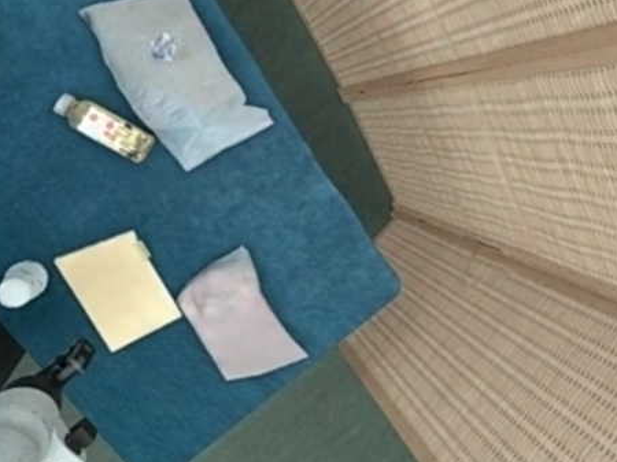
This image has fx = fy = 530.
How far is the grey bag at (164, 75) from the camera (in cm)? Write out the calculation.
Physical span ≈ 20.1 cm
Endpoints: (129, 100), (212, 42)
Apparent span = sqrt((212 - 129)^2 + (100 - 42)^2) = 101 px
Distance = focal length * physical span / apparent span = 530 * 20.1 / 101 = 105.5 cm
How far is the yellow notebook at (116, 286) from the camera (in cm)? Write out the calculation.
Physical span ≈ 21.6 cm
Endpoints: (95, 244), (142, 335)
Apparent span = sqrt((142 - 95)^2 + (335 - 244)^2) = 102 px
Distance = focal length * physical span / apparent span = 530 * 21.6 / 102 = 112.2 cm
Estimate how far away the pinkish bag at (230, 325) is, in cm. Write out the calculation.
Physical span ≈ 15.3 cm
Endpoints: (203, 342), (268, 304)
Apparent span = sqrt((268 - 203)^2 + (342 - 304)^2) = 75 px
Distance = focal length * physical span / apparent span = 530 * 15.3 / 75 = 108.1 cm
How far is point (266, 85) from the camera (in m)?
1.17
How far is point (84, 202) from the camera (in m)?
1.07
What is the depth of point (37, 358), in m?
1.06
